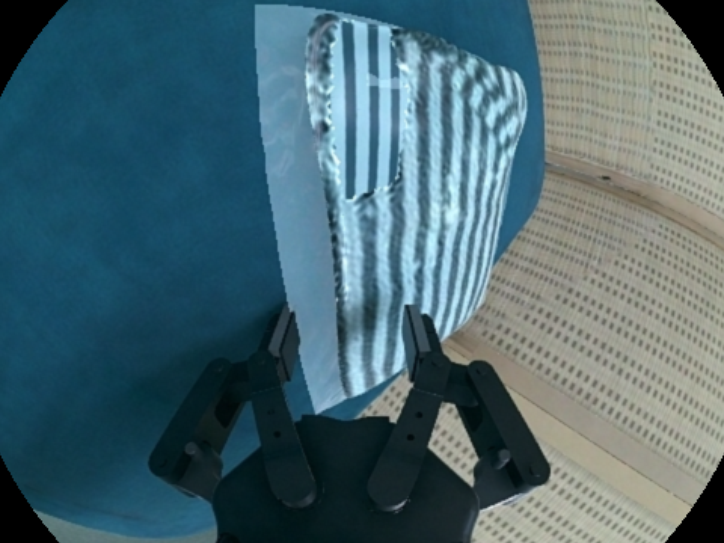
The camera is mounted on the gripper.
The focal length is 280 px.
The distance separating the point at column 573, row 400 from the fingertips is 392 mm.
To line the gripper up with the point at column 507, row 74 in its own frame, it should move 110 mm right and 148 mm up.
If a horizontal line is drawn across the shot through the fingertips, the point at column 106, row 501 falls below it.
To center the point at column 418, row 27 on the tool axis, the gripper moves 40 mm right and 166 mm up.
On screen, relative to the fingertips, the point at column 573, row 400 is lower.
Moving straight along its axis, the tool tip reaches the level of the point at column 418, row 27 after 64 mm.
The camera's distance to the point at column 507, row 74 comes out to 143 mm.
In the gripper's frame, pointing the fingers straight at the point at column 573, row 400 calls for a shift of 323 mm right and 217 mm down.
